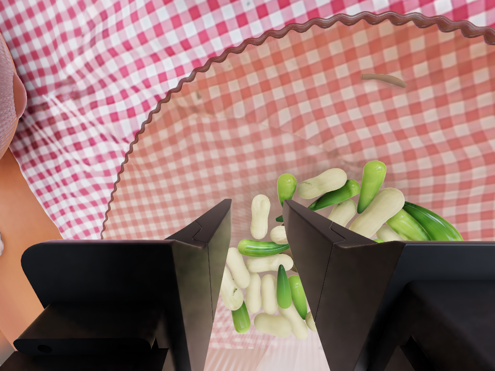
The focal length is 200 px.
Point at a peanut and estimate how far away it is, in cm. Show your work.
Position in the image: (335, 175)
Opposite edges: (297, 192), (346, 174)
Size in the image = sqrt((346 - 297)^2 + (192 - 174)^2) = 52 px
Actual size ≈ 3.6 cm
Depth = focal length * actual size / size in the image = 200 * 3.6 / 52 = 13.8 cm
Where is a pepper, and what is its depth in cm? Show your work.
Position in the image: (429, 219)
Opposite edges: (425, 231), (438, 215)
Size in the image = sqrt((438 - 425)^2 + (231 - 215)^2) = 21 px
Actual size ≈ 1.3 cm
Depth = focal length * actual size / size in the image = 200 * 1.3 / 21 = 12.4 cm
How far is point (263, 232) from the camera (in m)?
0.164
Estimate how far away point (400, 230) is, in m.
0.134
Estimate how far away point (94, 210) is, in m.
0.224
